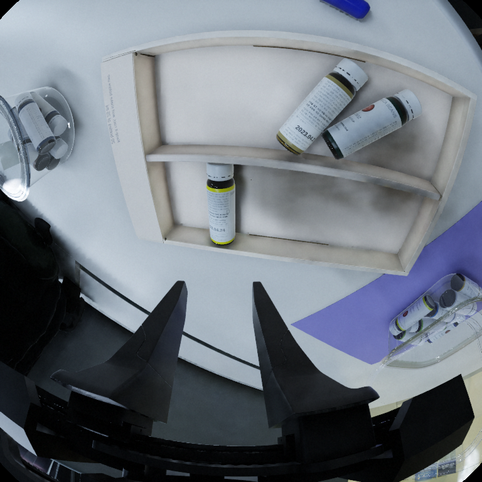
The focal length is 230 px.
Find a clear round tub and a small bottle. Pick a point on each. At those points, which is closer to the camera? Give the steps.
Clear round tub: pixel (42, 125), depth: about 13.3 cm
Small bottle: pixel (222, 192), depth: about 17.3 cm
Comparison: 13.3 < 17.3
Answer: clear round tub
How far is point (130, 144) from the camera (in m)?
0.156
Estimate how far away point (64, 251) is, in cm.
33.5
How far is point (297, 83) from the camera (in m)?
0.130
